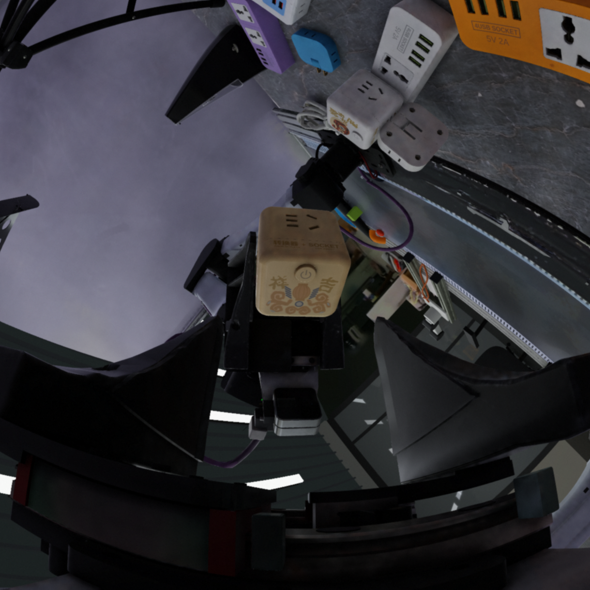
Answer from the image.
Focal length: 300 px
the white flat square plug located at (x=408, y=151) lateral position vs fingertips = right 104 mm
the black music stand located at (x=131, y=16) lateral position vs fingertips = left 212 mm
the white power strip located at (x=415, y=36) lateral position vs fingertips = right 89 mm
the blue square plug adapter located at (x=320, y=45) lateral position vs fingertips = right 24 mm
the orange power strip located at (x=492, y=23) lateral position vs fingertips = right 118 mm
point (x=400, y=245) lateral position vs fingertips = right 180 mm
